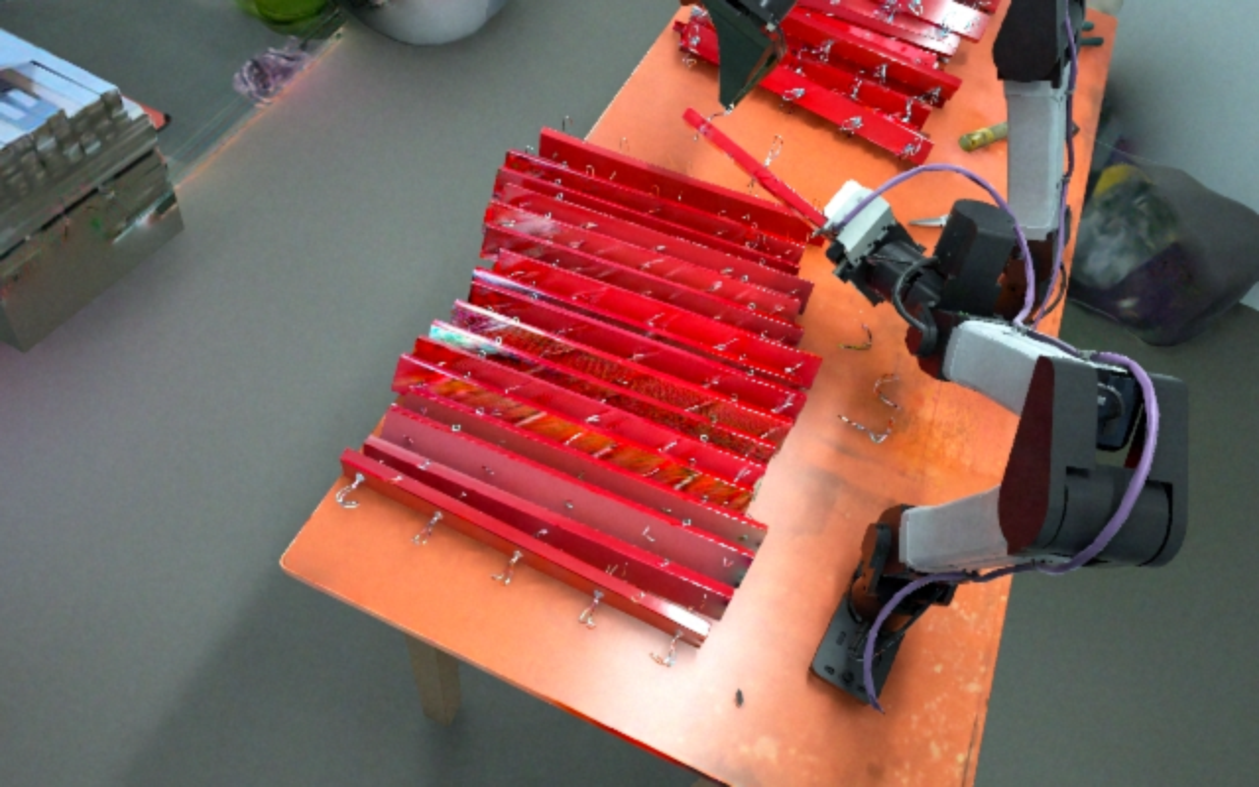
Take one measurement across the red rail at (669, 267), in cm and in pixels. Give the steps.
True span ~ 40.3 cm
Opposite edges: (486, 214), (800, 305)
Apparent span = sqrt((800 - 486)**2 + (305 - 214)**2) = 327 px
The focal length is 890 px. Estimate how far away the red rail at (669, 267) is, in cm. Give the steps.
Depth = focal length * true span / apparent span = 890 * 40.3 / 327 = 109.7 cm
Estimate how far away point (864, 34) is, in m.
1.38
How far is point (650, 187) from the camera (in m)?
1.20
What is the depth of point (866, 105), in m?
1.32
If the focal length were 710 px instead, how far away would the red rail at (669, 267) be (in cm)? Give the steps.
Depth = focal length * true span / apparent span = 710 * 40.3 / 327 = 87.5 cm
